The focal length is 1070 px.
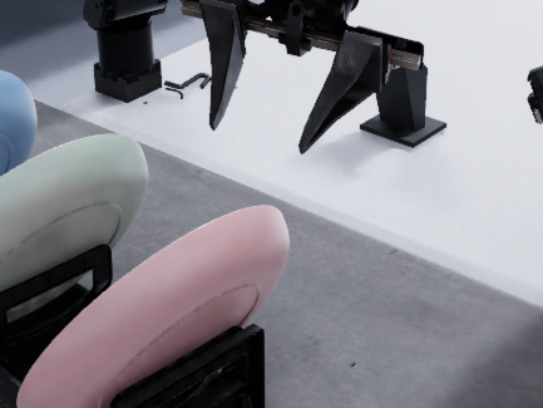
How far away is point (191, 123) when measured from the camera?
3.636 ft

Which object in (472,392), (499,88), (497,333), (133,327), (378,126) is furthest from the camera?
(499,88)

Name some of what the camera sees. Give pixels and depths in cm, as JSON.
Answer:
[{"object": "green plate", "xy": [85, 198], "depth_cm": 67.9}, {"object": "pink plate", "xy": [201, 296], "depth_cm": 58.0}]

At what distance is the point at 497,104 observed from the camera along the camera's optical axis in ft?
3.730

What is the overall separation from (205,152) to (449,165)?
0.236 metres

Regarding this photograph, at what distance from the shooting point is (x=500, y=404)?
2.404ft

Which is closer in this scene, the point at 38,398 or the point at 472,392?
the point at 38,398

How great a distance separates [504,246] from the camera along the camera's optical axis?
2.960ft

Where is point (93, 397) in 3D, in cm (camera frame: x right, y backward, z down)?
(-10.0, -59.4, 10.8)

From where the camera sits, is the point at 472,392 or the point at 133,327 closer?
the point at 133,327

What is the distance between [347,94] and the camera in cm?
72.6

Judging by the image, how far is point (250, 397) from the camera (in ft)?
2.338

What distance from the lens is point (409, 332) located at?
2.632 ft

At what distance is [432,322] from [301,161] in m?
0.272

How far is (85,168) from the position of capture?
26.27 inches

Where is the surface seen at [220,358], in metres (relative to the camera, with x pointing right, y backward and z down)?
(-0.032, -0.665, 0.096)

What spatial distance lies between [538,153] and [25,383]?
623mm

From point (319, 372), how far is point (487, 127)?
0.427 meters
